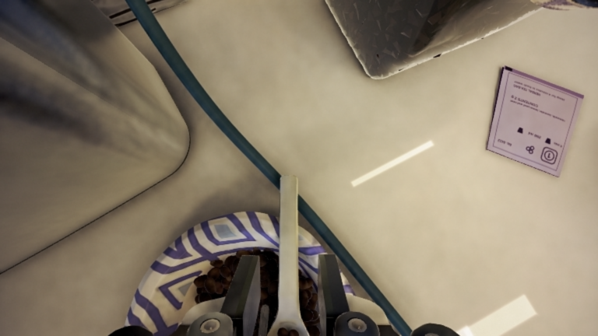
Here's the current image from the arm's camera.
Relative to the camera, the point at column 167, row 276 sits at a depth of 17.9 centimeters.
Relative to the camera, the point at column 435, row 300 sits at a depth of 20.6 centimeters.
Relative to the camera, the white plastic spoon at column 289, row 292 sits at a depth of 17.7 centimeters.
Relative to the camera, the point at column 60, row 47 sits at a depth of 10.4 centimeters.
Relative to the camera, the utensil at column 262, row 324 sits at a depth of 18.9 centimeters.
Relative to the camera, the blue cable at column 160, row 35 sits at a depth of 13.8 centimeters.
